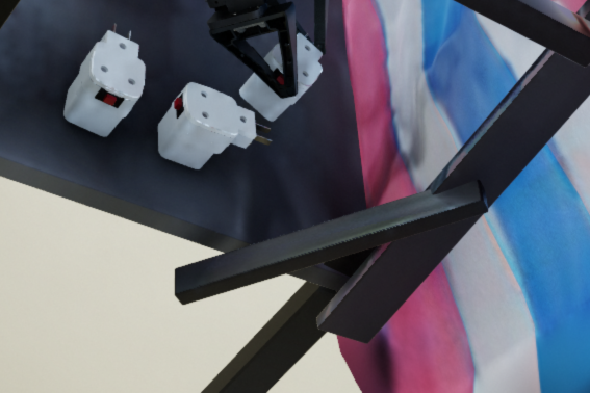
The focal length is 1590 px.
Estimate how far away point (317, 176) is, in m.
1.277
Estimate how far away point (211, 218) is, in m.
1.169
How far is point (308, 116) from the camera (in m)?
1.323
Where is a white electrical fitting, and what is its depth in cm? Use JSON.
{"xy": [196, 128], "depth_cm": 116.0}
